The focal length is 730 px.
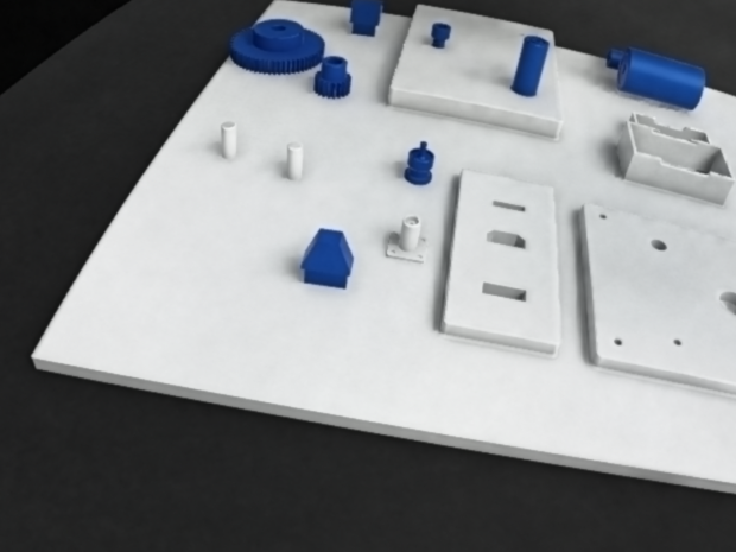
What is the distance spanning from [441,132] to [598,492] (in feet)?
0.776

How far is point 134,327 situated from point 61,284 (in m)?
0.054

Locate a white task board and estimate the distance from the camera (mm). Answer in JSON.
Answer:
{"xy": [647, 305], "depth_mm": 315}

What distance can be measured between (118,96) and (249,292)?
210mm

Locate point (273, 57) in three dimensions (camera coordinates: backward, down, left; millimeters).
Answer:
(-451, -141, 61)

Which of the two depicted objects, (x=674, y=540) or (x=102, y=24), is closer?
(x=674, y=540)

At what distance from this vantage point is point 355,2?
494mm

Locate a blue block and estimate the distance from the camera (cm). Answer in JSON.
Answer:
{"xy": [330, 252], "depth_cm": 29.8}

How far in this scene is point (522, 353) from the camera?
0.295 meters

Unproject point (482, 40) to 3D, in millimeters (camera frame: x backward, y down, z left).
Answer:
(-496, -169, -78)

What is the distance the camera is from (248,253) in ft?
1.066

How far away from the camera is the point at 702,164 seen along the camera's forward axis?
427 mm

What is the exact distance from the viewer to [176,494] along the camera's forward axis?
24.0 cm

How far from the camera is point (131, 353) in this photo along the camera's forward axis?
27.6cm

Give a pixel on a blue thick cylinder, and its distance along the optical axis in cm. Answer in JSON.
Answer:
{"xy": [642, 65], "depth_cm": 47.3}

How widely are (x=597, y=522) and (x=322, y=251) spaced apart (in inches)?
6.02

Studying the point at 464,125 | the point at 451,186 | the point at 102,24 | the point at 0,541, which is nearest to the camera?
the point at 0,541

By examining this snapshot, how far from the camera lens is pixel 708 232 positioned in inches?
14.96

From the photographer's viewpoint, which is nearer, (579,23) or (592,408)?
(592,408)

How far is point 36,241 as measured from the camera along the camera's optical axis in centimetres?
33.2
